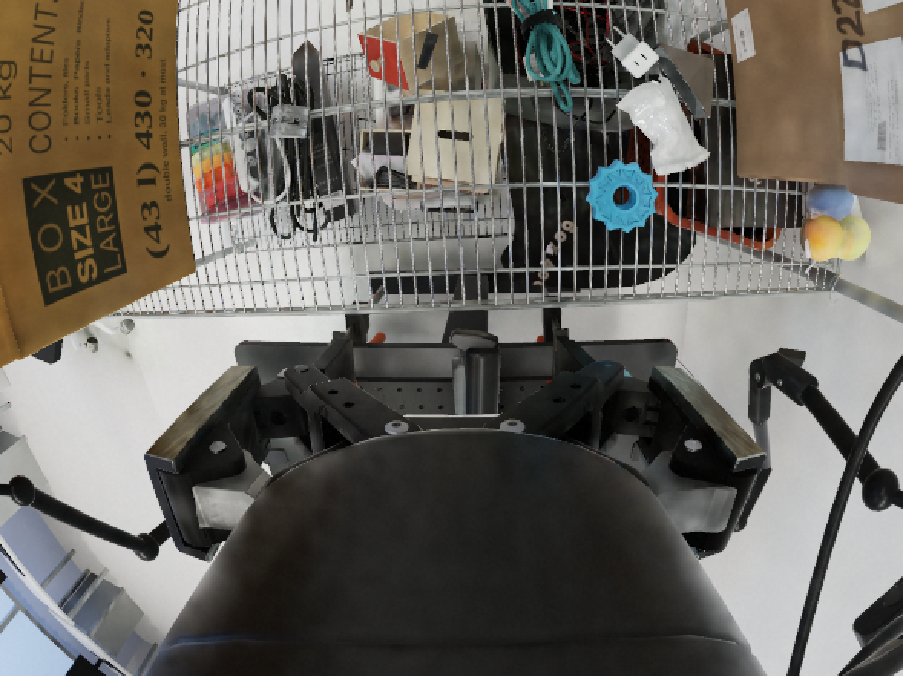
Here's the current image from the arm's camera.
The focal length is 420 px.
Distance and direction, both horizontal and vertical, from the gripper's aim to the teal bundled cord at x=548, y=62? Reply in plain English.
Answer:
Slide 100 mm right and 237 mm up.
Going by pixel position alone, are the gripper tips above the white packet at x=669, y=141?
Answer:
No.
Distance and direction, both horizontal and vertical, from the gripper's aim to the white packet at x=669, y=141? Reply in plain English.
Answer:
Slide 242 mm right and 157 mm up.
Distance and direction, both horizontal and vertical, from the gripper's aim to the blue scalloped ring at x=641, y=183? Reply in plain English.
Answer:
Slide 208 mm right and 107 mm up.
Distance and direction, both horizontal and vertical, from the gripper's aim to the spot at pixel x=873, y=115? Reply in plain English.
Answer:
Slide 328 mm right and 166 mm up.
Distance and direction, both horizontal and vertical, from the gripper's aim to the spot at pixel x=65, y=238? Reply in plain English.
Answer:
Slide 422 mm left and 65 mm up.
